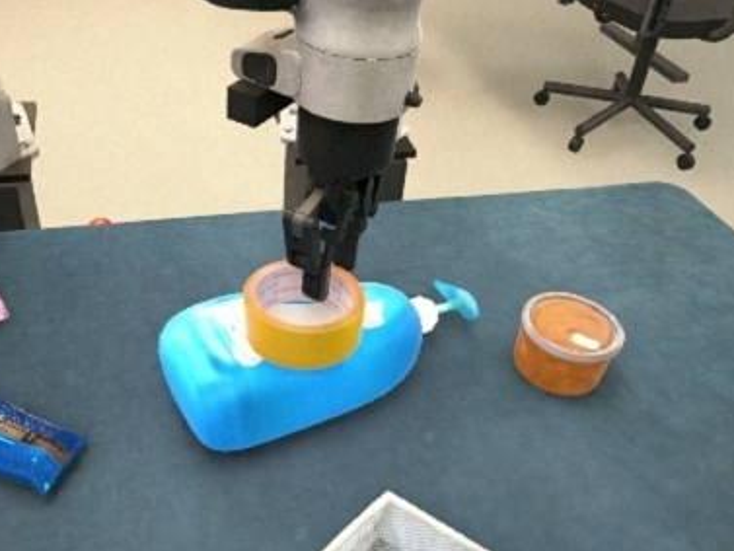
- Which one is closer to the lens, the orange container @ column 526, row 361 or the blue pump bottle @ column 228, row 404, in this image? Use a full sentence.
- Looking at the orange container @ column 526, row 361 and the blue pump bottle @ column 228, row 404, the camera sits closer to the blue pump bottle.
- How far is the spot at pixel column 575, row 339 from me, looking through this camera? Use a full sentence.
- The distance from the camera to the spot at pixel column 575, row 339 comes out to 71.2 cm.
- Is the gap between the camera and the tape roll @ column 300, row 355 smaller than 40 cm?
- No.
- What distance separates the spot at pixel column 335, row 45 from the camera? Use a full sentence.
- From where the picture was taken, the spot at pixel column 335, row 45 is about 50.2 cm away.
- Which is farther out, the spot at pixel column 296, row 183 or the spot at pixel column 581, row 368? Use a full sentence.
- In this photo, of the spot at pixel column 296, row 183 and the spot at pixel column 581, row 368, the more distant one is the spot at pixel column 296, row 183.
